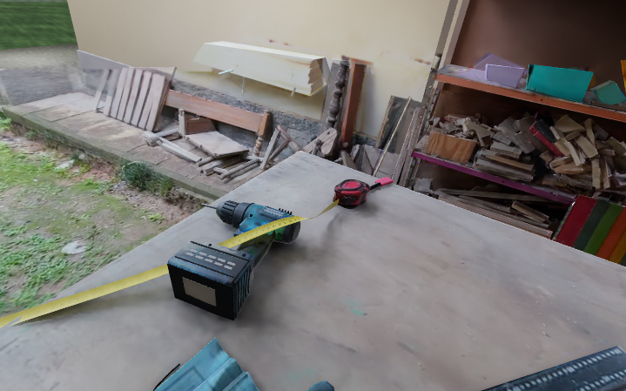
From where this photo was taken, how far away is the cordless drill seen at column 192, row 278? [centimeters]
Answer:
It's roughly 45.7 centimeters from the lens.
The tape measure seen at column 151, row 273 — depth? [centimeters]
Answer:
Its depth is about 50.3 centimeters.
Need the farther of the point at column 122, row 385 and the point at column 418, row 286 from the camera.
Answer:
That's the point at column 418, row 286.
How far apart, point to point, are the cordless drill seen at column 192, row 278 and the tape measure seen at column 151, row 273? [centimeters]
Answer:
roughly 9.0 centimeters
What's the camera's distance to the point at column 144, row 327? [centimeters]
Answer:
Looks like 45.4 centimeters.
